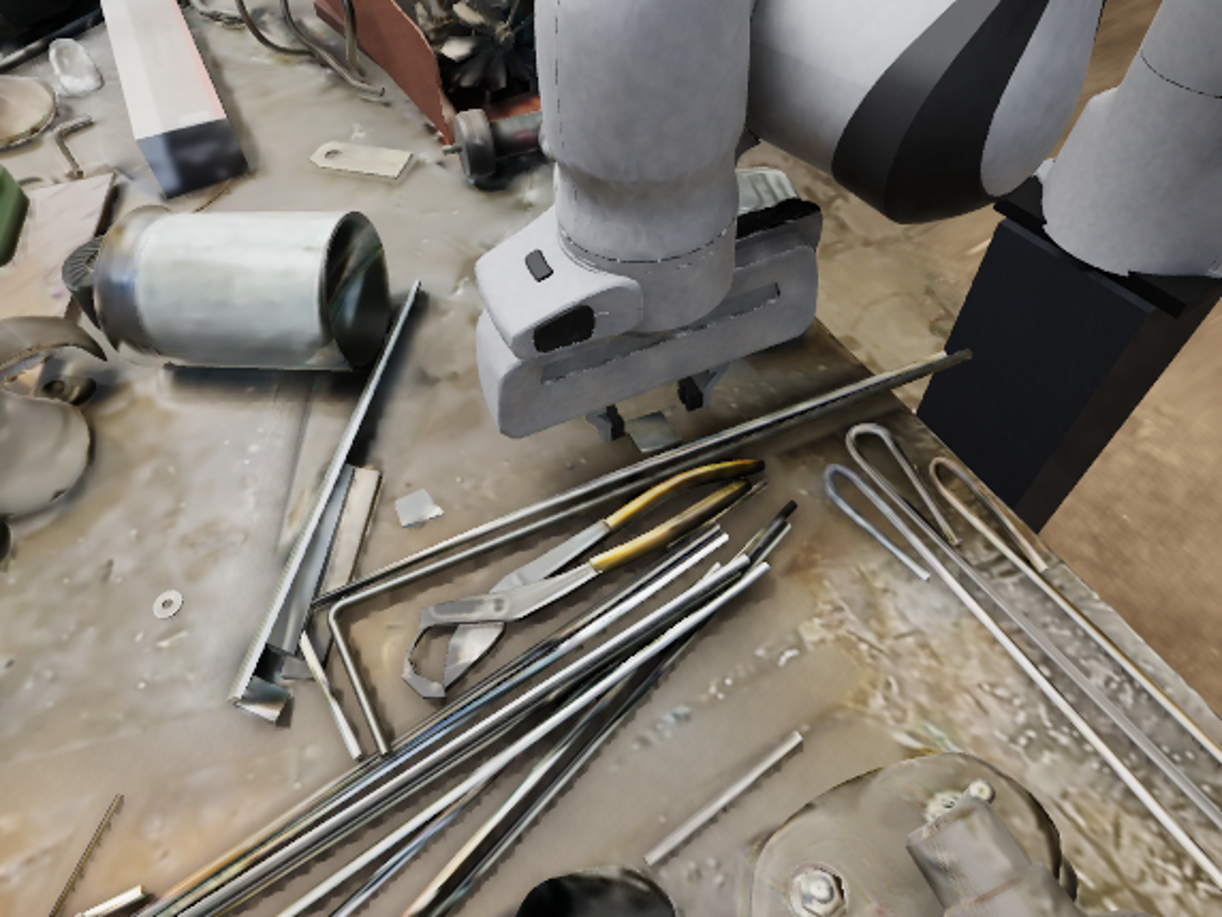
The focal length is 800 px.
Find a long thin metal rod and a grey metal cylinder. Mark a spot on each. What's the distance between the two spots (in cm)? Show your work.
Long thin metal rod: pixel (351, 789), depth ≈ 40.5 cm
Grey metal cylinder: pixel (298, 291), depth ≈ 51.0 cm
Gap across the image ≈ 27.7 cm
Depth gap = 51.0 − 40.5 = 10.5 cm
Straight-line distance = √(gap across the image² + depth gap²) = √(27.7² + 10.5²) = 29.6 cm
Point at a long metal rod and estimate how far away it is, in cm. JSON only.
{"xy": [868, 494], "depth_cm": 48.0}
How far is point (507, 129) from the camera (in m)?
0.698
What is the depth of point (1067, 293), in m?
0.671
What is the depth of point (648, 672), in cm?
43.4
